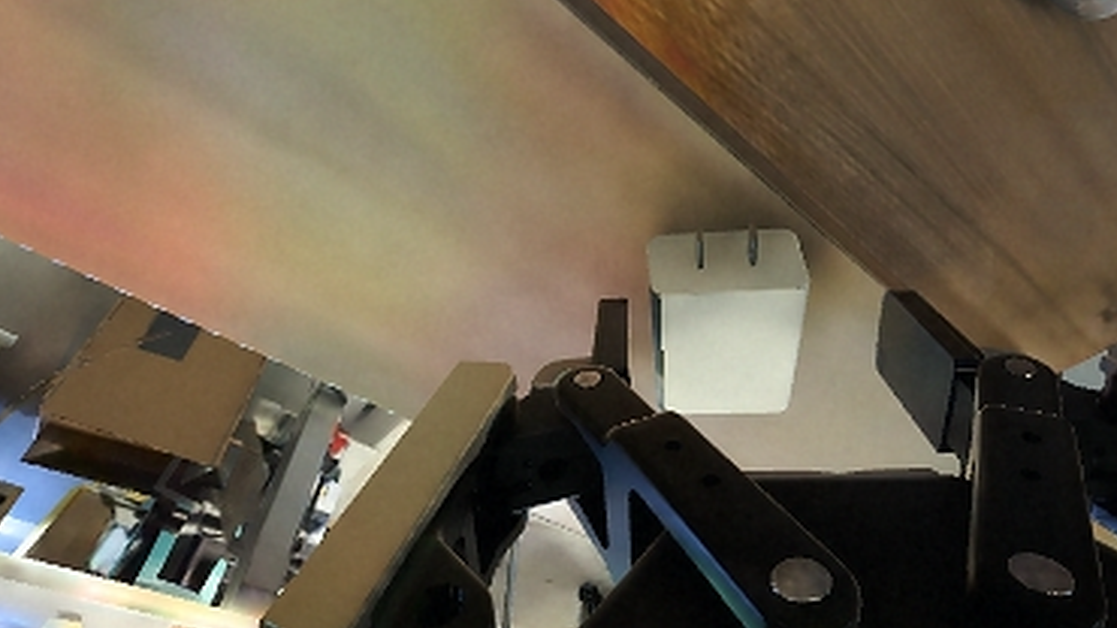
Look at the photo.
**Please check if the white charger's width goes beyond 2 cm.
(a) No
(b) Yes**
b

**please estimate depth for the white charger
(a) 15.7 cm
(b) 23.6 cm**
a

